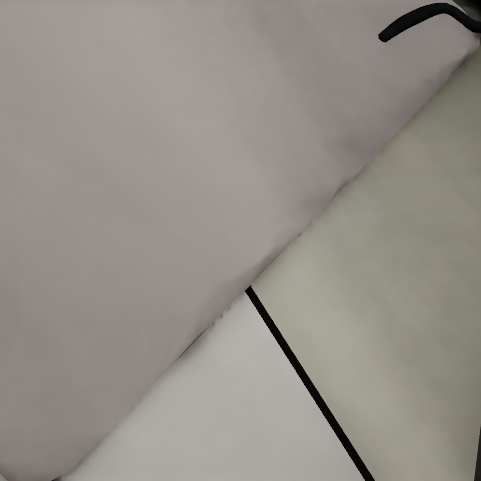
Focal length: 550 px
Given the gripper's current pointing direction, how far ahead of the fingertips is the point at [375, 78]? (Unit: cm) The point at [375, 78]: 8.6 centimetres.
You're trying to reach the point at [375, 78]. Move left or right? Hmm, right.
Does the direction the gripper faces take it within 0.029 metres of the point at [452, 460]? Nope.
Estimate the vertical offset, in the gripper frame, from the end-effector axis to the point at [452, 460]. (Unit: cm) It's 2.7 centimetres down in the gripper's frame.
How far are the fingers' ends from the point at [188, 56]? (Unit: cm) approx 10.0 centimetres
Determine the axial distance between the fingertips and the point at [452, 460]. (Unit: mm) Around 38 millimetres to go.
